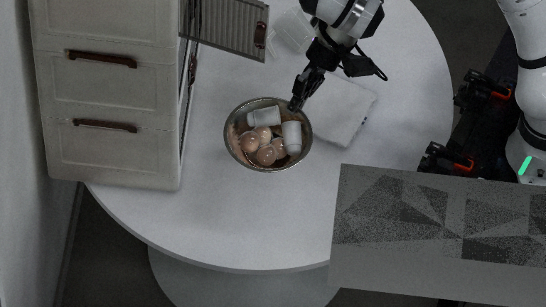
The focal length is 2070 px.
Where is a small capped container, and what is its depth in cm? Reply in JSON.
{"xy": [267, 114], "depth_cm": 447.5}
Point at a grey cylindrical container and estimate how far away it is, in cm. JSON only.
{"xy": [291, 131], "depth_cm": 445.6}
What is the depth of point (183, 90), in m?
4.500
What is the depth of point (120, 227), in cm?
546.8
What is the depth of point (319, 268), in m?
5.407
